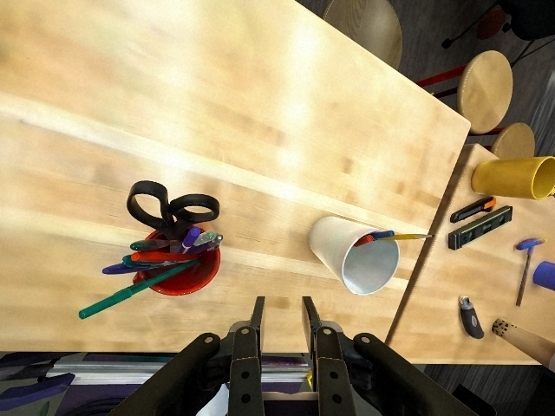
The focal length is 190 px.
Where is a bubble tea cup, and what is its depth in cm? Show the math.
Location: (540, 354)
Edge pixels: (522, 350), (533, 332)
Size in pixels = √((533 - 522)² + (350 - 332)²) = 21 px
Physical size ≈ 6.3 cm
Distance from the camera = focal length · physical size / size in pixels = 190 · 6.3 / 21 = 57.0 cm
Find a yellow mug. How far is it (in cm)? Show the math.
Location: (506, 180)
Edge pixels: (512, 158), (512, 197)
Size in pixels = 197 - 158 = 39 px
Physical size ≈ 8.2 cm
Distance from the camera = focal length · physical size / size in pixels = 190 · 8.2 / 39 = 39.9 cm
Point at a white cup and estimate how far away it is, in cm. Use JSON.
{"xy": [337, 237], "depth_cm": 28.8}
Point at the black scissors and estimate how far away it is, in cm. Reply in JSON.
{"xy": [175, 229], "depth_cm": 19.9}
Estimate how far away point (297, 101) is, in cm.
31.6
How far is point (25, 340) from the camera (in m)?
0.269
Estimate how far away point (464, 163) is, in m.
0.465
